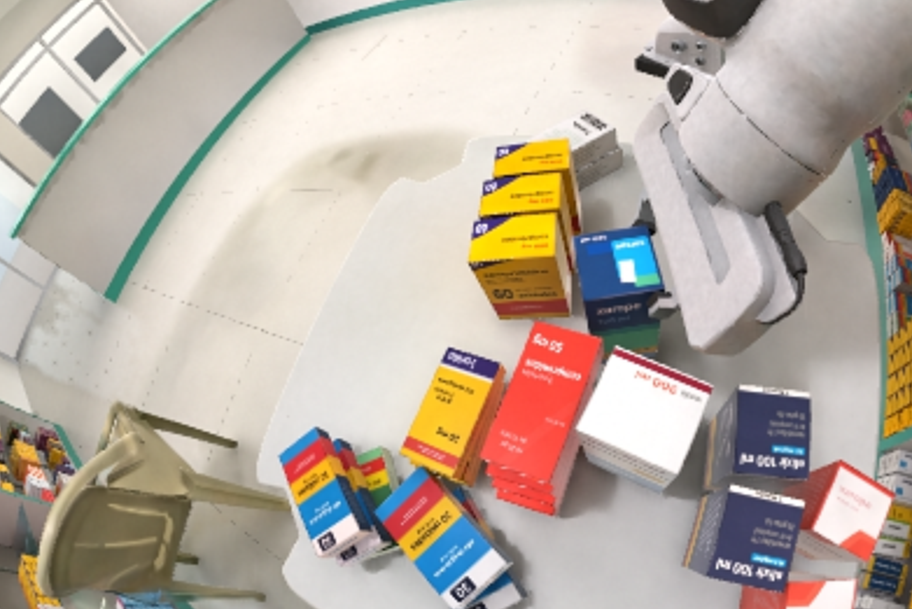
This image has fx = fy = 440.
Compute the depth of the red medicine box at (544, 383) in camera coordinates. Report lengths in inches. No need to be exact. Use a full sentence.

The red medicine box at (544, 383) sits 13 inches from the camera.

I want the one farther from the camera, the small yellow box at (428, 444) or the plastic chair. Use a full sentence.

Of the small yellow box at (428, 444) and the plastic chair, the one farther from the camera is the plastic chair.

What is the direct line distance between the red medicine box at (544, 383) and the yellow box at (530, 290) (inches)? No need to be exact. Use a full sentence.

A straight line from the red medicine box at (544, 383) to the yellow box at (530, 290) would be 5 inches long.

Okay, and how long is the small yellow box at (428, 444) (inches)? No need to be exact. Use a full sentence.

Based on the photo, the length of the small yellow box at (428, 444) is estimated at 4 inches.

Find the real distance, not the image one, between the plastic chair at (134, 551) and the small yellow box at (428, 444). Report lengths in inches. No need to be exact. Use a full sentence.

The plastic chair at (134, 551) and the small yellow box at (428, 444) sit about 36 inches from each other.

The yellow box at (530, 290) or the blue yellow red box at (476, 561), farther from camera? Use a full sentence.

As for the yellow box at (530, 290) and the blue yellow red box at (476, 561), the farther away is the yellow box.

